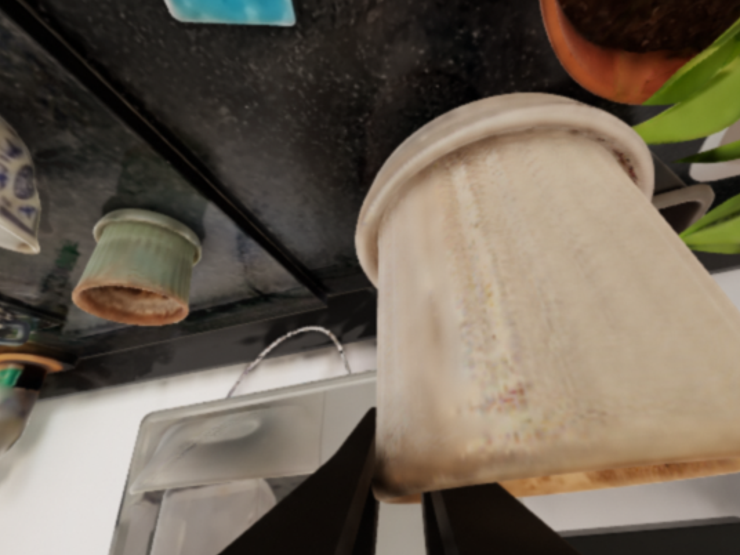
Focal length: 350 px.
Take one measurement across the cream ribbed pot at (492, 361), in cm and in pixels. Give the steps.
Physical span ≈ 12.1 cm
Opposite edges: (575, 101), (612, 488)
Apparent span = sqrt((612 - 575)^2 + (488 - 101)^2) = 389 px
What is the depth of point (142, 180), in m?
0.35
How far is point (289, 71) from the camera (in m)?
0.29
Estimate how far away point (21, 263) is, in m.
0.44
